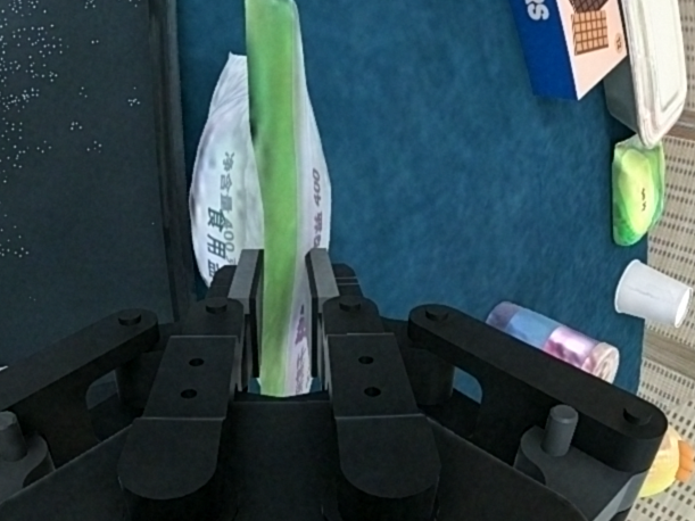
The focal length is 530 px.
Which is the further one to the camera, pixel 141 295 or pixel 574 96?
pixel 574 96

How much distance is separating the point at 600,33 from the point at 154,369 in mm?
413

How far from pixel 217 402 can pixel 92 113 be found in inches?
7.81

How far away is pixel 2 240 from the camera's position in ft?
0.695

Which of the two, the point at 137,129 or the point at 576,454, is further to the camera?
the point at 137,129

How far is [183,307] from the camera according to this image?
0.269m

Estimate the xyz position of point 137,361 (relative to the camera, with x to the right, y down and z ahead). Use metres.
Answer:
(-0.043, 0.021, 0.103)

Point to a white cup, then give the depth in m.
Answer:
(637, 299), 0.589 m

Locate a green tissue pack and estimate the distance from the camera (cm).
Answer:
(648, 165), 49.5 cm

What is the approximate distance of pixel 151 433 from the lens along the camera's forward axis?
0.062 meters

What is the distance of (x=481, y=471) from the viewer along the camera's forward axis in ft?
0.227

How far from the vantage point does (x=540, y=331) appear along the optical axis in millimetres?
406

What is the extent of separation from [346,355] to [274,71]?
64mm

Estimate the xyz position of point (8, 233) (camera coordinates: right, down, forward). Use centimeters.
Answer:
(-15.8, -1.1, 21.3)

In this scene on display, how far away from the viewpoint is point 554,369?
0.092m

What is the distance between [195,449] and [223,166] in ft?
0.443

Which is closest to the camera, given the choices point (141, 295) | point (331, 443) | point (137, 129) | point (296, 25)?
point (331, 443)

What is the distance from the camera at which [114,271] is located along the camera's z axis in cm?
25.0

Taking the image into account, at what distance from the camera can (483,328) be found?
10.7cm
